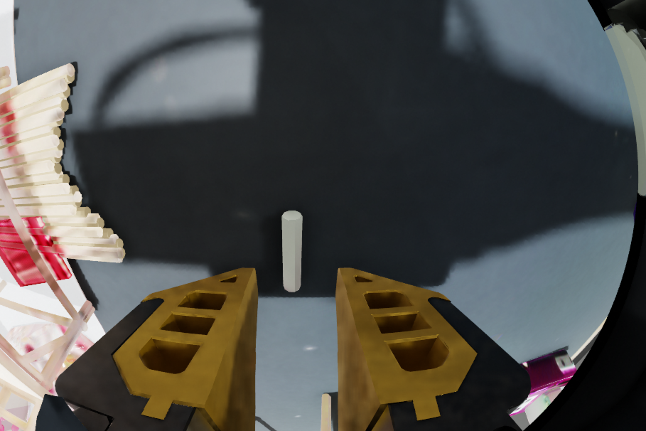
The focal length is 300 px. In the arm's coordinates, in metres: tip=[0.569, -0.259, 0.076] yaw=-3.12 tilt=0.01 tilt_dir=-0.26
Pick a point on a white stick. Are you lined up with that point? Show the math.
White stick: at (295, 225)
Going straight down, the gripper lands at: (297, 259)
Gap right in the image ≈ -0.001 m
Gap up in the image ≈ 0.015 m
Image right, in the arm's axes = (cos(yaw), sin(yaw)) = (cos(-3.12), sin(-3.12)) = (-1.000, -0.022)
Image up, in the arm's axes = (-sin(yaw), cos(yaw)) = (0.022, -1.000)
Move = gap right * image right + gap up * image up = -0.001 * (-1.000, -0.022) + 0.015 * (0.022, -1.000) = (0.001, -0.015) m
Goal = tip + move = (0.569, -0.259) + (0.001, -0.015) = (0.570, -0.274) m
Length of the move = sqrt(0.001^2 + (-0.015)^2) = 0.015 m
Lined up (within 0.02 m)? 0.015 < 0.02, so yes
